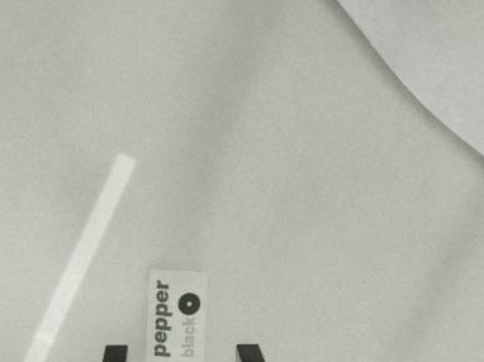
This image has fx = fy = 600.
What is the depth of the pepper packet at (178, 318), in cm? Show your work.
Actual span ≈ 2.2 cm
Opposite edges: (147, 317), (205, 319)
Span in the image = √((205 - 147)² + (319 - 317)²) = 58 px
Depth = focal length · actual span / span in the image = 600 · 2.2 / 58 = 22.8 cm
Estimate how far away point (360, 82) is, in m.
0.229
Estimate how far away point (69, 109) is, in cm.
22.9
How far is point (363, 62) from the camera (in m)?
0.228
